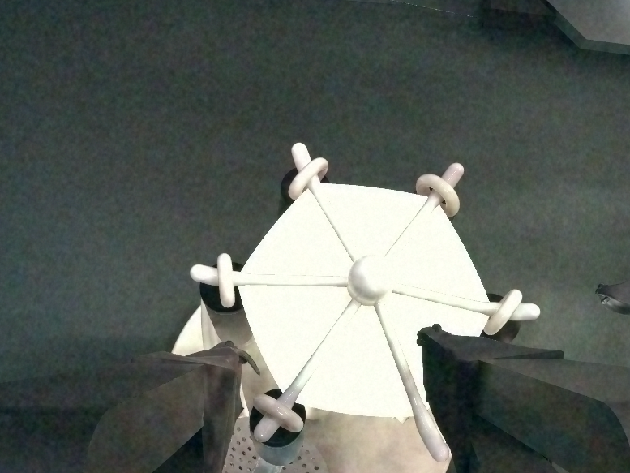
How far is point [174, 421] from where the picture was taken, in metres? 0.104 m
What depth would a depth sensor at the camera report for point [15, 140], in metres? 0.411 m
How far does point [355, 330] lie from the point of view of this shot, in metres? 0.184 m
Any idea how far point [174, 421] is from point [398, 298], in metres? 0.090 m
